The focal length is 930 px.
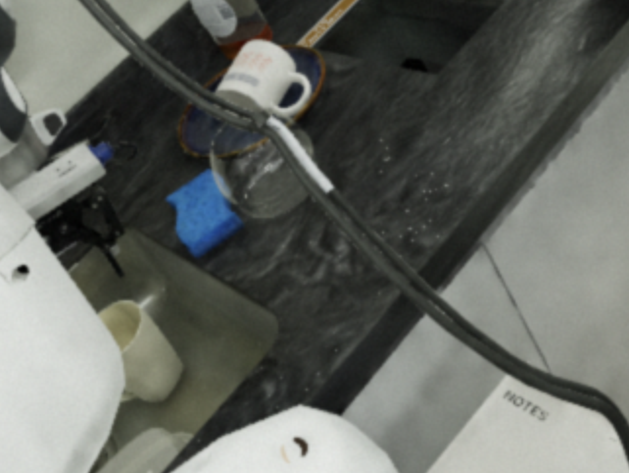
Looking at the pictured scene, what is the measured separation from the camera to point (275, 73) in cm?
119.9

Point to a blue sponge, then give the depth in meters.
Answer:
[210,210], 1.127 meters

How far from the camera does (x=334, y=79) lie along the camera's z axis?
1.245 metres

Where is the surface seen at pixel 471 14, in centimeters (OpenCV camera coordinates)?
(21.4, -30.4, 126.7)

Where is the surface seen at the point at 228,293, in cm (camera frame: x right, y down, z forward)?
(-10.2, 6.5, 110.3)

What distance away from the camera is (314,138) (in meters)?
1.176

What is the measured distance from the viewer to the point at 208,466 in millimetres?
453

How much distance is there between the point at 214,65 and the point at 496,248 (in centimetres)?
59.4

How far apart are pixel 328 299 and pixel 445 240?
0.134 m

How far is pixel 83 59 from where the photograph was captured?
1.300m

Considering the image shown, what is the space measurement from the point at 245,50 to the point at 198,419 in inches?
18.60

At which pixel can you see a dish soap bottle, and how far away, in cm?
(232,12), 132.4 cm

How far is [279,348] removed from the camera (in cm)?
96.3

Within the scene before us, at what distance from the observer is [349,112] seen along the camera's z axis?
117.9cm

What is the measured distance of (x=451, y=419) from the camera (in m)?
1.065
